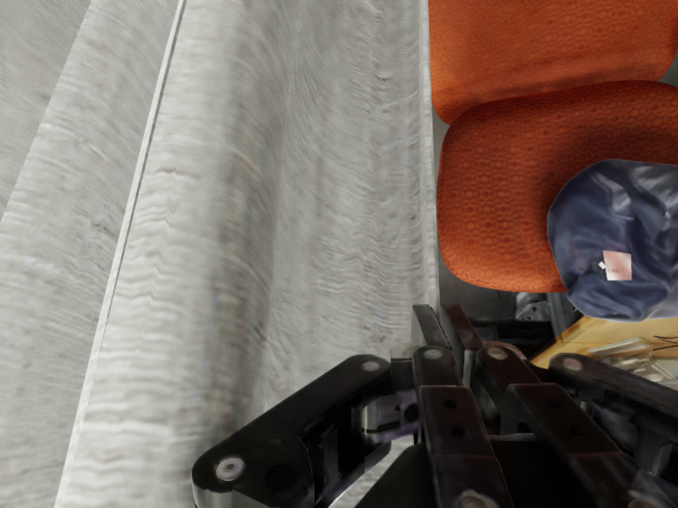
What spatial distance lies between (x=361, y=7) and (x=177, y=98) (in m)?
0.259

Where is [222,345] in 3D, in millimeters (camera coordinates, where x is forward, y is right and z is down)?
(117, -30, 24)

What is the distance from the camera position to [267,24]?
17.9 cm

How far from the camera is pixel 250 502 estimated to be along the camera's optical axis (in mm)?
79

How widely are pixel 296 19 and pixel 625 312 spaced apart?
2.345ft

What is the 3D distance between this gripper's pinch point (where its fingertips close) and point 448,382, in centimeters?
6.1

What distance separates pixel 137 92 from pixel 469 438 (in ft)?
0.915

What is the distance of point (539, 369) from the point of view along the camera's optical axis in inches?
5.04

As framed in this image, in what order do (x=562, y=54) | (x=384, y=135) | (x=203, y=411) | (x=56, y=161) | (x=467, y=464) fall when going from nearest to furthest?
(x=467, y=464) → (x=203, y=411) → (x=56, y=161) → (x=384, y=135) → (x=562, y=54)

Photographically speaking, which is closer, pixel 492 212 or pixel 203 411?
pixel 203 411

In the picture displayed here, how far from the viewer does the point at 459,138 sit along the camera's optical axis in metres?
0.897

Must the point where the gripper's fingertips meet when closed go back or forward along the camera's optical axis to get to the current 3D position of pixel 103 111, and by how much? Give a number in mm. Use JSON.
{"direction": "forward", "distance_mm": 75}

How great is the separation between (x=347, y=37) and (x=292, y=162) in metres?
0.141

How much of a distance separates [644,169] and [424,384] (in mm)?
765

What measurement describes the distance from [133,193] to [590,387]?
13.1 centimetres

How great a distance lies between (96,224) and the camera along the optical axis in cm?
23.1

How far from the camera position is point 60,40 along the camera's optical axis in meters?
0.337

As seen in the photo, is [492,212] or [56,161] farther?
[492,212]

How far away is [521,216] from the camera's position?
842mm

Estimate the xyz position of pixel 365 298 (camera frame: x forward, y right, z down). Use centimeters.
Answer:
(24.5, 1.4, 2.4)

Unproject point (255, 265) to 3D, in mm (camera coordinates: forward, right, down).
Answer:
(140, -26, 4)

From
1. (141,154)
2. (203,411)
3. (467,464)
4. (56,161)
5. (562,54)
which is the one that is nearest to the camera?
(467,464)

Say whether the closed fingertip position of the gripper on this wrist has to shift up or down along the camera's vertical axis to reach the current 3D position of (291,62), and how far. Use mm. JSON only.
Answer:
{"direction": "up", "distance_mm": 122}

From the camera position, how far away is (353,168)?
27.9 cm

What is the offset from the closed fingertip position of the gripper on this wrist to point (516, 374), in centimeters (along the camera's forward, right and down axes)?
(-5.7, 0.9, 0.2)

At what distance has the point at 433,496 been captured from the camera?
3.18 inches

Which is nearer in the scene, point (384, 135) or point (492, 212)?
point (384, 135)
